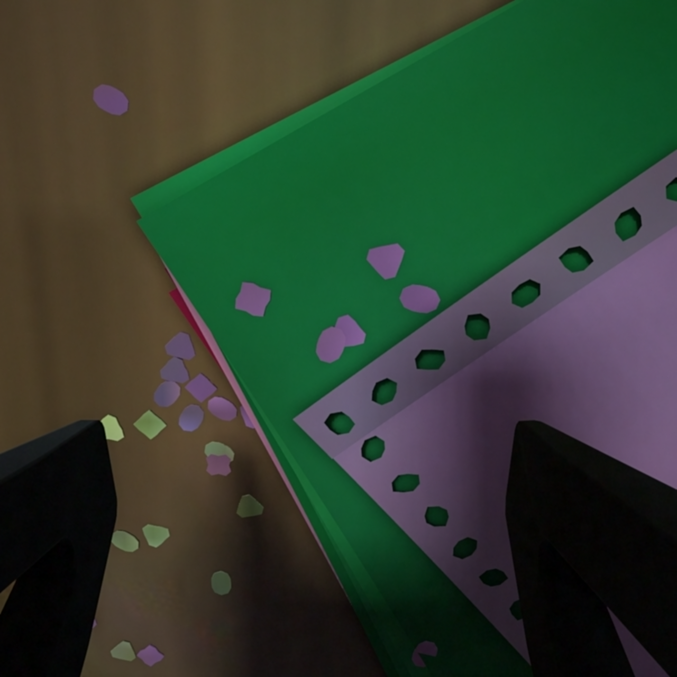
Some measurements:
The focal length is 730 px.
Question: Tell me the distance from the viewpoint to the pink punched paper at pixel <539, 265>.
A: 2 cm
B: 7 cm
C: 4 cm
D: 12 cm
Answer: D

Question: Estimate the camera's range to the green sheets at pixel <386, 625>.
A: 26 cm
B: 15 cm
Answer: B

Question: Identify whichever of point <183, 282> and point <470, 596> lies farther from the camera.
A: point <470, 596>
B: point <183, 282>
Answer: A

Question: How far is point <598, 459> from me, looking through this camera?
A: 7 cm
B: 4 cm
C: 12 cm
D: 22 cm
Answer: A

